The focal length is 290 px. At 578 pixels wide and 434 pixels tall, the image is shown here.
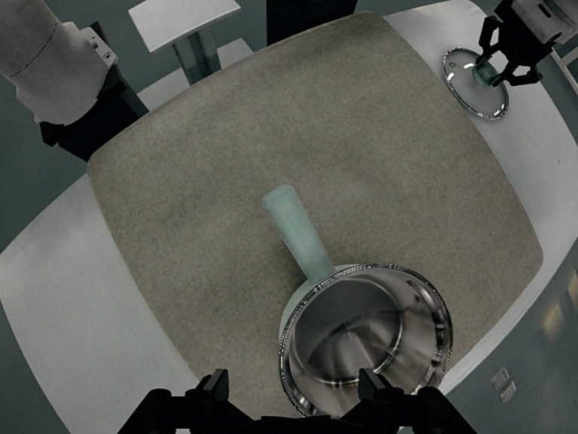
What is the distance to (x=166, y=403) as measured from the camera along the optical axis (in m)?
0.109

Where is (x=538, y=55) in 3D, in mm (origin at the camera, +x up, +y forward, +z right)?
(205, 229, 317)

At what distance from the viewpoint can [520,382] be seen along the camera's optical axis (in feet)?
3.594

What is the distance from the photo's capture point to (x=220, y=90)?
0.347 meters

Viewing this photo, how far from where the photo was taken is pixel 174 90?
1.200 meters

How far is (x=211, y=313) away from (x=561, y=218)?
25.83 inches

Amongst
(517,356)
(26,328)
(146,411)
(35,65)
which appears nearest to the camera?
(146,411)

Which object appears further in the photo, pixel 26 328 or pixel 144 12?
pixel 144 12

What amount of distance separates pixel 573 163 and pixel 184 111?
31.04 inches

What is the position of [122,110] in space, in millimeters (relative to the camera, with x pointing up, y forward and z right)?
(183, 418, -286)

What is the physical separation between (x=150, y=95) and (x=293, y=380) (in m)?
1.380

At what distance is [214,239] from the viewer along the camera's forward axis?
320mm

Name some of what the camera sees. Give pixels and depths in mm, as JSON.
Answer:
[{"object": "clear glass lid", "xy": [472, 88], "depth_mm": 402}]

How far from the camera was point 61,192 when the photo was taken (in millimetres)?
1122

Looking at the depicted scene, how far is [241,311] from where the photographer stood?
310 millimetres

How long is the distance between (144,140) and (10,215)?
1.559 metres

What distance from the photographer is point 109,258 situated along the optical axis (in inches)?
13.87

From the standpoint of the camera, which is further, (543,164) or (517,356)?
(517,356)
